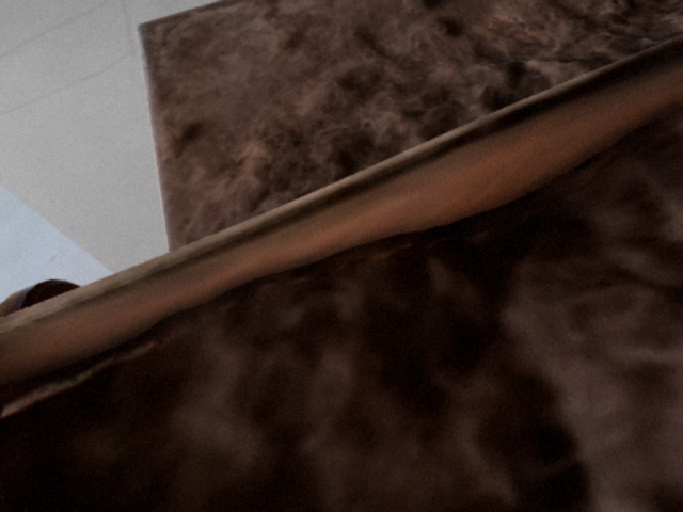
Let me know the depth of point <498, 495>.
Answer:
8.1 cm
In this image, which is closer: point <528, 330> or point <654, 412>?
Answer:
Point <654, 412>
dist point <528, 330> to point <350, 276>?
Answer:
4.6 cm
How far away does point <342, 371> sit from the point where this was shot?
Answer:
9.0 cm
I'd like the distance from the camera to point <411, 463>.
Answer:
8.7 cm
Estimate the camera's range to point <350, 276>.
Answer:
10.0 cm
